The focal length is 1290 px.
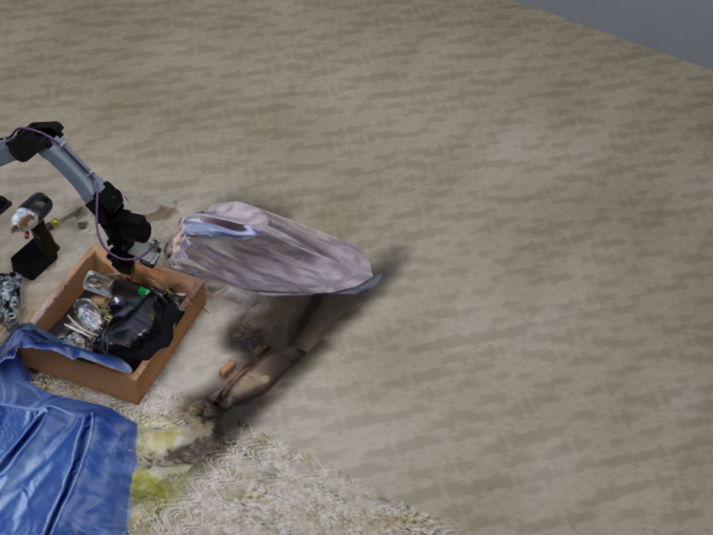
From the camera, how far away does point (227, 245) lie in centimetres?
352.2

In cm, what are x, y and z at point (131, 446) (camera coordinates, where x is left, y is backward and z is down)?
(56.4, -324.1, 44.9)

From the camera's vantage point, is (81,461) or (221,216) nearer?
(81,461)

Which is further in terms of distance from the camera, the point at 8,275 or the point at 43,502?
the point at 8,275

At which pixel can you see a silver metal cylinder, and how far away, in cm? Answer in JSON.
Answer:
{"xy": [93, 282], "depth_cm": 352.9}

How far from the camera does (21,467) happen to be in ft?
10.393

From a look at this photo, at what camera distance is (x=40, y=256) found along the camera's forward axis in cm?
363.0

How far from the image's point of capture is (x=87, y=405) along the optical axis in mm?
3315

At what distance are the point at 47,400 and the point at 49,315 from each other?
9.83 inches

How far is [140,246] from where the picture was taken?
342.3cm

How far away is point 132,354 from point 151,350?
4.9cm

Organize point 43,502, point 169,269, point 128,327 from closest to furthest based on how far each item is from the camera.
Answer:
point 43,502 → point 128,327 → point 169,269

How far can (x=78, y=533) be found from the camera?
3.050m

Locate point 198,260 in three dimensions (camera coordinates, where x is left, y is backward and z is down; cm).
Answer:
(43.6, -355.4, -2.0)

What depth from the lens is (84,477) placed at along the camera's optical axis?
10.326ft

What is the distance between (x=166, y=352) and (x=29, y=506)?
0.551 m

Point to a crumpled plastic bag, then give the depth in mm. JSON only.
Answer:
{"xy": [85, 315], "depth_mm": 3442}

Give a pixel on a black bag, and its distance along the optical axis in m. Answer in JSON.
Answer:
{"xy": [134, 344], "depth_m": 3.298}

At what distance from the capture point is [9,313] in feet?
11.344

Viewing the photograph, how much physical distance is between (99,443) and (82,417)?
102 mm
